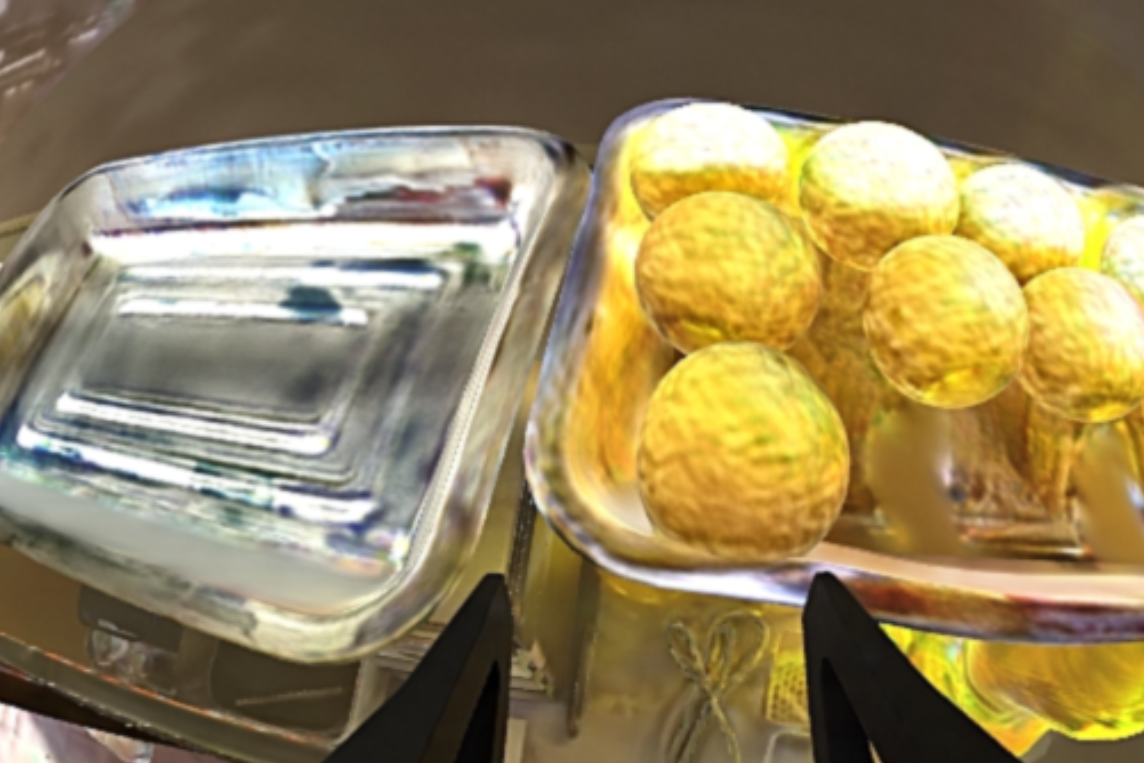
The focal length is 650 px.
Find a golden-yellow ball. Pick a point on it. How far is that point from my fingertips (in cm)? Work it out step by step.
Where the fingertips would meet: pixel (659, 595), depth ≈ 11.5 cm
Golden-yellow ball: pixel (777, 474), depth ≈ 13.8 cm
Ahead = object depth - fingertip depth = 13.8 - 11.5 = 2.3 cm
Right of the fingertips ≈ 2.6 cm
Down from the fingertips ≈ -2.2 cm
Total distance = √(ahead² + right² + down²) = √(2.3² + 2.6² + (-2.2)²) = 4.1 cm
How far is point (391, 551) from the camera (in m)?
0.182
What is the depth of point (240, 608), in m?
0.134
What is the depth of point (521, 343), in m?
0.166
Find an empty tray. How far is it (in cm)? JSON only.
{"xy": [147, 423], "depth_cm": 20.4}
